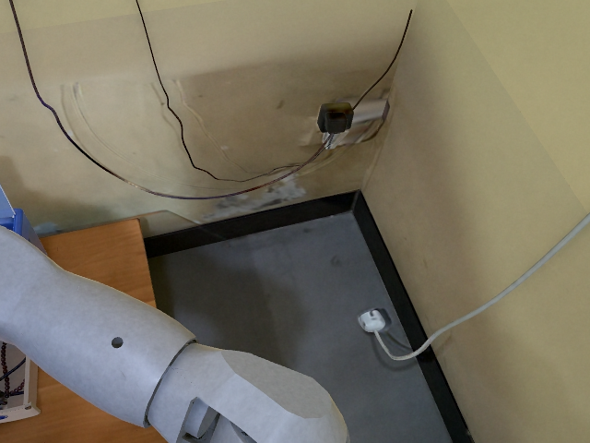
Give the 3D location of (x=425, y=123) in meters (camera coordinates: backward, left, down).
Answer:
(-1.086, -0.232, -0.175)

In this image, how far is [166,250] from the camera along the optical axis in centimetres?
142.7

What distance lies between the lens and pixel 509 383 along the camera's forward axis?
1011 mm

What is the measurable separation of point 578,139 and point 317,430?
47.3cm

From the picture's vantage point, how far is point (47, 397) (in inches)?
39.36

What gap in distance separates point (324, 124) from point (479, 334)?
0.469 meters

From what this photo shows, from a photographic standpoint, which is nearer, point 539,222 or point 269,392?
point 269,392

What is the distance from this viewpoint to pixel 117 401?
53.9cm

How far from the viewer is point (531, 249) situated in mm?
869

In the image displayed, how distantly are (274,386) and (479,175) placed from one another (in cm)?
56.5

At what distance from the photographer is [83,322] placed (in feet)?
1.803

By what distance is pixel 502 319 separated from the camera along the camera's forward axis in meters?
0.985

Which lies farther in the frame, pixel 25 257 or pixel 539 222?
pixel 539 222

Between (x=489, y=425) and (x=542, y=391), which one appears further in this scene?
(x=489, y=425)

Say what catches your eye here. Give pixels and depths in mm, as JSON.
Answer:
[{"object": "dark bead necklaces", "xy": [3, 398], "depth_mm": 981}, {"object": "white cord", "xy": [527, 273], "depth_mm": 834}]

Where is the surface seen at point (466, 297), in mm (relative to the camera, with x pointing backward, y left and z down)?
(-1085, -305, 135)

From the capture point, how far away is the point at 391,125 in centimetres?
122.7

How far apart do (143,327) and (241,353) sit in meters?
0.093
